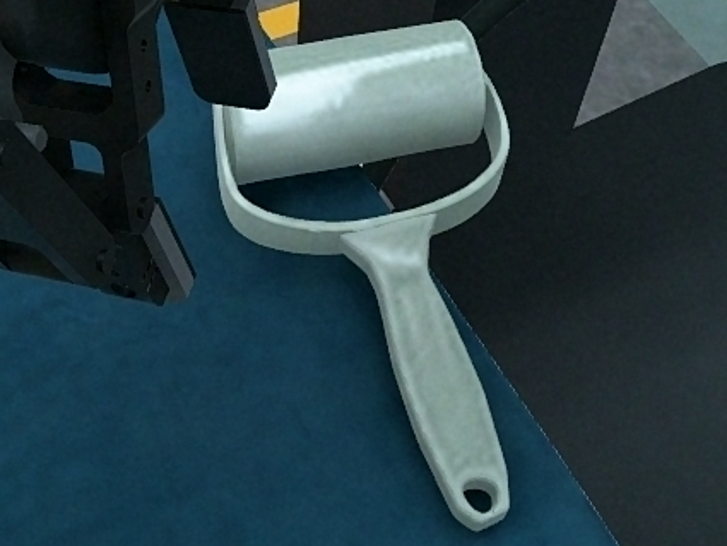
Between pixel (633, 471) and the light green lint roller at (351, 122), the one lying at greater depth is pixel (633, 471).
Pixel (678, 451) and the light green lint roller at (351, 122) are 60 cm apart.
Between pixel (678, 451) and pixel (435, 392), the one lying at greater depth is pixel (678, 451).
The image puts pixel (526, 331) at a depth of 106 cm.
